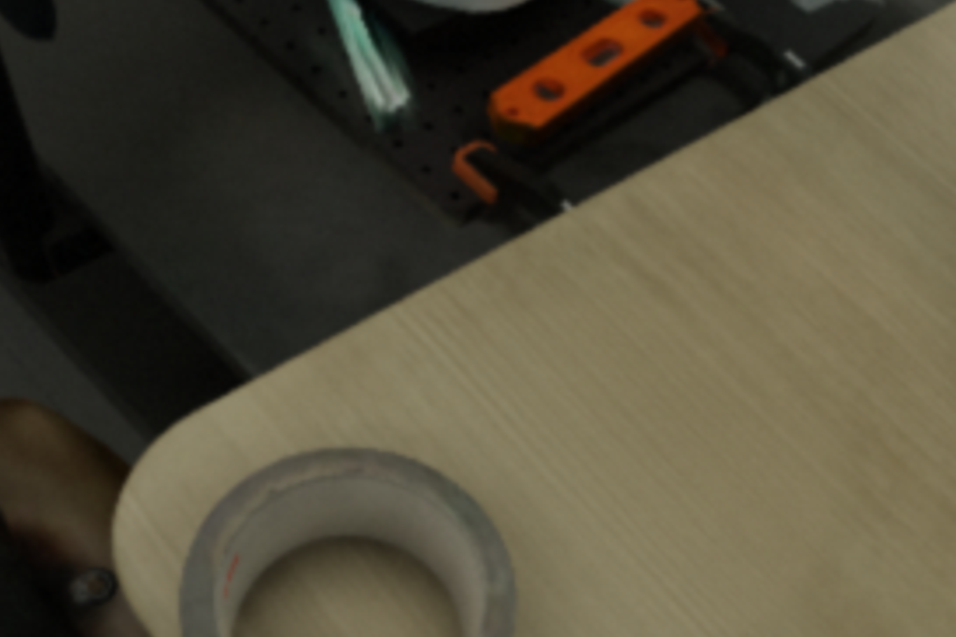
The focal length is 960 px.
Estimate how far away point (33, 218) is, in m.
0.530
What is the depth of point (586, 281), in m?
0.415
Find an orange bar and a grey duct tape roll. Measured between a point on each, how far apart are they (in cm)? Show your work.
Orange bar: at (513, 113), depth ≈ 60.3 cm
Grey duct tape roll: at (485, 586), depth ≈ 28.4 cm
Difference across the image ≈ 23.7 cm
Depth difference = 60.3 - 28.4 = 31.9 cm
Total distance = √(difference across the image² + depth difference²) = √(23.7² + 31.9²) = 39.7 cm
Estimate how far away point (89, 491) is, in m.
0.593
